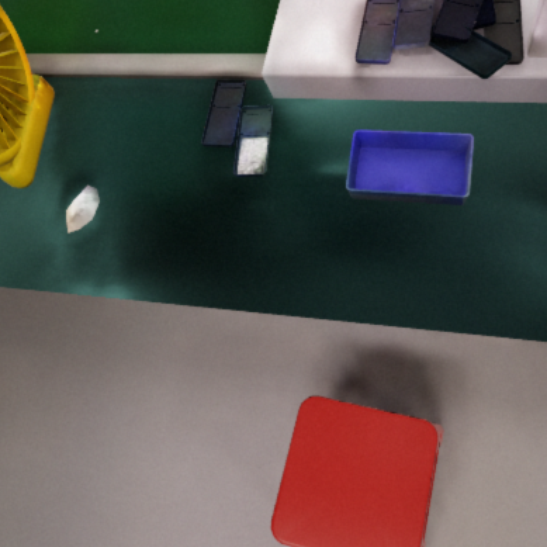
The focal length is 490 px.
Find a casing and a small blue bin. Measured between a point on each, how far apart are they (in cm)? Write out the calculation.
Casing: pixel (453, 16), depth ≈ 69.9 cm
Small blue bin: pixel (412, 155), depth ≈ 72.0 cm
Difference across the image ≈ 20.0 cm
Depth difference = 72.0 − 69.9 = 2.1 cm
Total distance = √(difference across the image² + depth difference²) = √(20.0² + 2.1²) = 20.1 cm
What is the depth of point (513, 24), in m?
0.71
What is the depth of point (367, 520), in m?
0.91
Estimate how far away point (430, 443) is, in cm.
94.2
